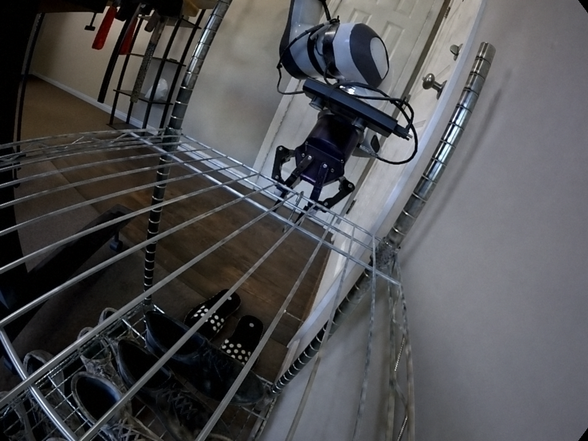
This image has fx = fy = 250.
Operator: Find the distance between the wire shoe rack at pixel <428, 179> and the camera. Measure in meters. Reply in plain English.
Robot: The wire shoe rack at pixel <428, 179> lies at roughly 0.263 meters from the camera.
Operator: Tell me if the point at <77, 302> is nearer to the camera than 1 meter.
Robot: Yes.
Operator: Which is nearer to the camera, would you say: the point at <301, 377> or the point at <407, 255>? Reply in plain English.
Robot: Comparing the point at <301, 377> with the point at <407, 255>, the nearer to the camera is the point at <407, 255>.
Operator: Camera-wise, the point at <541, 348> or the point at <314, 225>, which is closer? Reply in plain English.
Robot: Comparing how far the point at <541, 348> and the point at <314, 225> are from the camera, the nearer is the point at <541, 348>.
Operator: What's the 3D distance the wire shoe rack at pixel <428, 179> to the point at <77, 302> in meters? Reply in plain English.
Robot: Going straight from the wire shoe rack at pixel <428, 179> to the point at <77, 302> covers 0.906 meters.
Operator: Is the point at <534, 81> at a shallower depth than the point at <448, 204>?
Robot: Yes.
Operator: Please determine how far apart the point at <534, 81> and the point at <301, 377> are. Measure in meters. Reply in plain English.
Robot: Between the point at <534, 81> and the point at <301, 377>, the distance is 0.616 meters.
